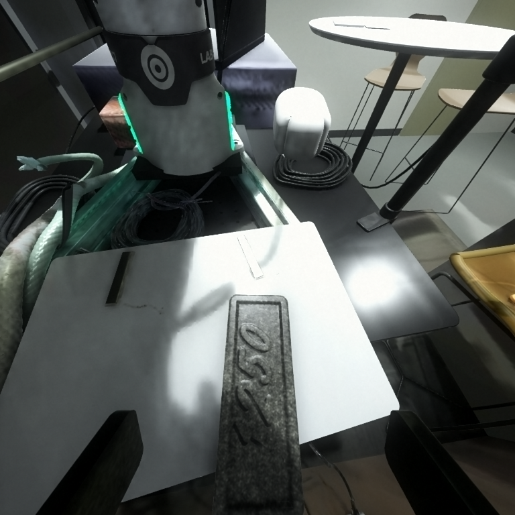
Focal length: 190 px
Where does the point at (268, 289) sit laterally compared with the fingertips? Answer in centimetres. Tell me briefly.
0.9 cm right, approximately.
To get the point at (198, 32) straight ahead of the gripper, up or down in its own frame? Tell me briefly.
The gripper should go up.
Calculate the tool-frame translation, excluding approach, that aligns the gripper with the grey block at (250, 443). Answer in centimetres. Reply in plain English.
0.6 cm left and 6.3 cm down to line up with the grey block.
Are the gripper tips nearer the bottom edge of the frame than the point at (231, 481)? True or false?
False.
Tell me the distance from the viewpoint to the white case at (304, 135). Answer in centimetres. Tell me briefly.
The camera is 34.6 cm from the white case.
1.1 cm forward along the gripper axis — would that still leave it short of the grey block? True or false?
true
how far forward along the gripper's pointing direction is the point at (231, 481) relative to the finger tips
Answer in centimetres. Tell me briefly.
1.4 cm along the approach axis.
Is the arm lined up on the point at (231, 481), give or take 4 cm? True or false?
false
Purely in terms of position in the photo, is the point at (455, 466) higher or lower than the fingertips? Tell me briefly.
In the photo, the point at (455, 466) appears lower than the fingertips.
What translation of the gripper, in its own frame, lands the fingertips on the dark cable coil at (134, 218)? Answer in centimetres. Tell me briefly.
I'd say 19.0 cm left, 7.4 cm up and 22.6 cm forward.
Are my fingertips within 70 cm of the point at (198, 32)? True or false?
true
